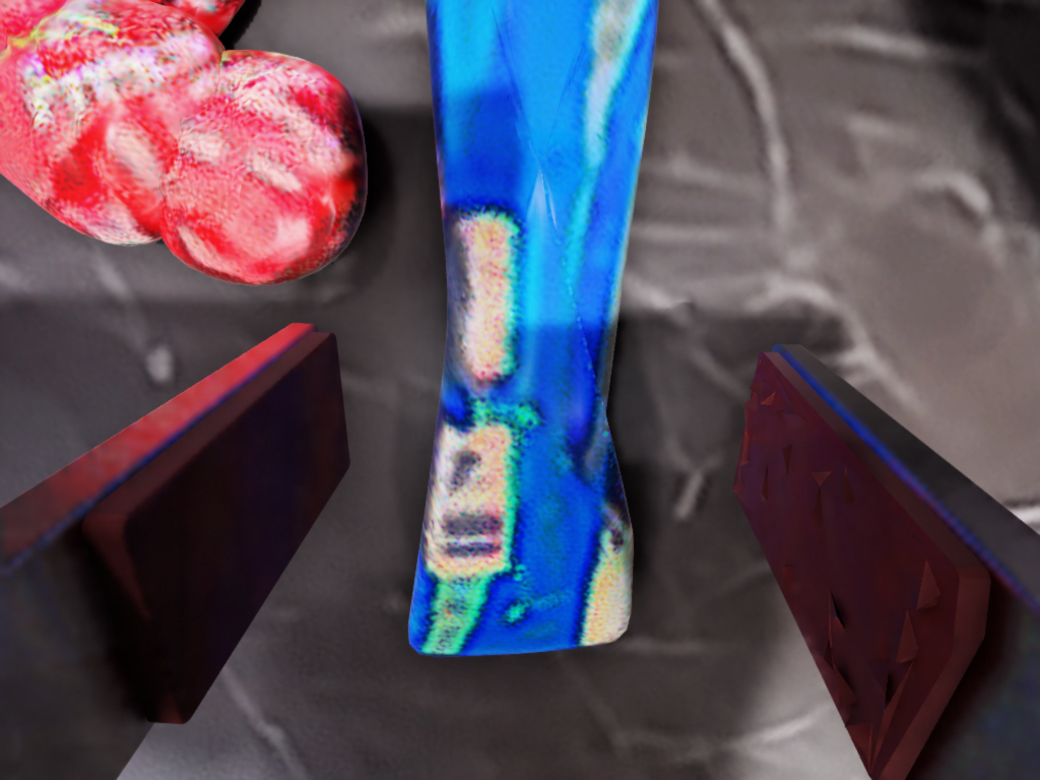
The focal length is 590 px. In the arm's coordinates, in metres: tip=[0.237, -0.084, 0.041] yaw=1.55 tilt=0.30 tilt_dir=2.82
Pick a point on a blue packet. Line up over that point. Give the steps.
Blue packet: at (573, 115)
Going straight down, the gripper lands at: (532, 397)
Error right in the picture ≈ 0.004 m
Error up in the picture ≈ 0.044 m
Picture right, in the arm's axes = (cos(yaw), sin(yaw)) = (cos(1.55), sin(1.55)) = (0.021, 1.000)
Picture up, in the arm's axes = (-sin(yaw), cos(yaw)) = (-1.000, 0.021)
Move = error right * picture right + error up * picture up = 0.004 * (0.021, 1.000) + 0.044 * (-1.000, 0.021) = (-0.044, 0.005) m
New position = tip + move = (0.237, -0.084) + (-0.044, 0.005) = (0.193, -0.079) m
Distance to move = sqrt((-0.044)^2 + 0.005^2) = 0.044 m
Lined up to begin with (within 0.02 m)? 0.044 >= 0.02, so no
